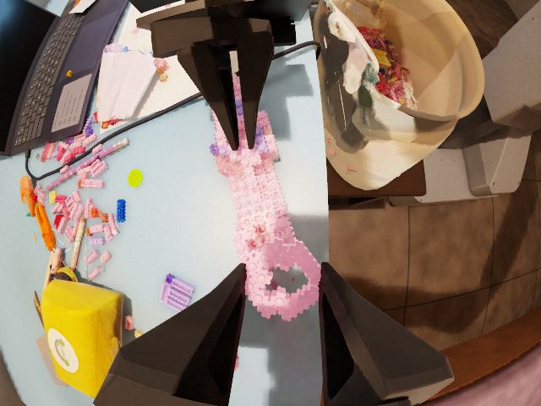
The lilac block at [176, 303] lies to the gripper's left.
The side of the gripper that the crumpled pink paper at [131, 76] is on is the left.
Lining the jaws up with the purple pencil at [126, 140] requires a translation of 0.169 metres left and 0.042 metres up.
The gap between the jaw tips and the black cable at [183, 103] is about 0.194 metres.
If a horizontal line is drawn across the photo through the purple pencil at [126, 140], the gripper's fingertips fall below it.
